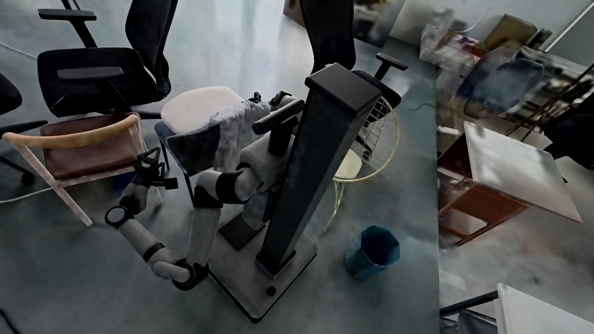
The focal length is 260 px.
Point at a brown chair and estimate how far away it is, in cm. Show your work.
Location: (72, 151)
Edge pixels: (45, 181), (116, 113)
Span in pixels = sqrt((116 - 45)^2 + (181 - 113)^2) = 98 px
Physical span: about 44.4 cm
Depth = focal length * physical span / span in pixels = 260 * 44.4 / 98 = 117.8 cm
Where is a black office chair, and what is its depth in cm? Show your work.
Location: (147, 20)
Edge pixels: (37, 58), (167, 59)
Span in pixels = sqrt((167 - 37)^2 + (59 - 58)^2) = 130 px
Physical span: about 72.4 cm
Depth = focal length * physical span / span in pixels = 260 * 72.4 / 130 = 144.8 cm
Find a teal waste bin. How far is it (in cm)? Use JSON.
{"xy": [368, 263], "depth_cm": 135.8}
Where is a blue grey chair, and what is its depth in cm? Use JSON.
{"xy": [193, 160], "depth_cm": 112.6}
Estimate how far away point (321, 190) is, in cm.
75.2
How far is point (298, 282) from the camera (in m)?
1.474
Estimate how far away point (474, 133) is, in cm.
207.9
